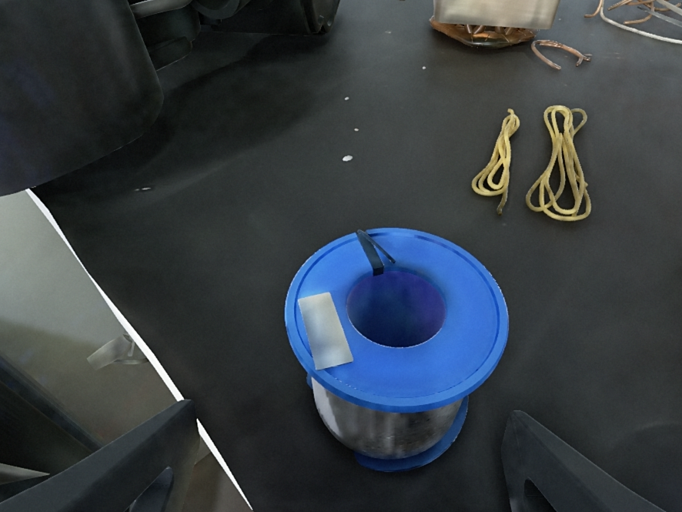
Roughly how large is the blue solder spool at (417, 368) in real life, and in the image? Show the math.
Real span ≈ 6.2 cm
Endpoints: (359, 229), (449, 446)
Span in pixels = √((449 - 359)² + (446 - 229)²) = 235 px
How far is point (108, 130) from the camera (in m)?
0.168
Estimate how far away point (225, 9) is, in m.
0.206
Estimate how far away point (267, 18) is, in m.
0.251
